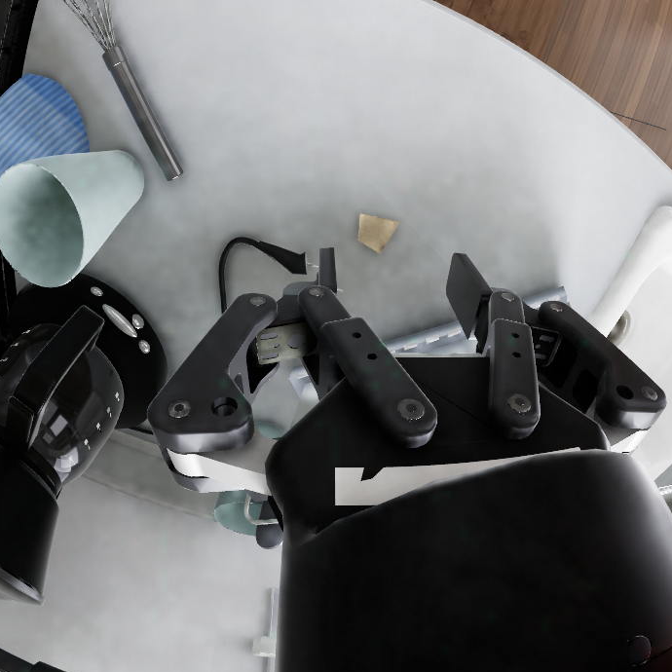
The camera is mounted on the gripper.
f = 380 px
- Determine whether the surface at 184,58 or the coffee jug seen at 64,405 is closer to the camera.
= surface at 184,58
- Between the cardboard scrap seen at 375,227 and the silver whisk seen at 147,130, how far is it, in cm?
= 21.2
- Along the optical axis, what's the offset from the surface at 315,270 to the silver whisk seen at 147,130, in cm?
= -10.3
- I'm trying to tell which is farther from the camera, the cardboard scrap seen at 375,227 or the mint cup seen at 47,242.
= cardboard scrap
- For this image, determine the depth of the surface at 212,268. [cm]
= 34.6
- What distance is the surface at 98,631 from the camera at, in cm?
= 29.7
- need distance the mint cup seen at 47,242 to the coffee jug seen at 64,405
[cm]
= 14.3
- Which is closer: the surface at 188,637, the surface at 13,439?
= surface at 13,439
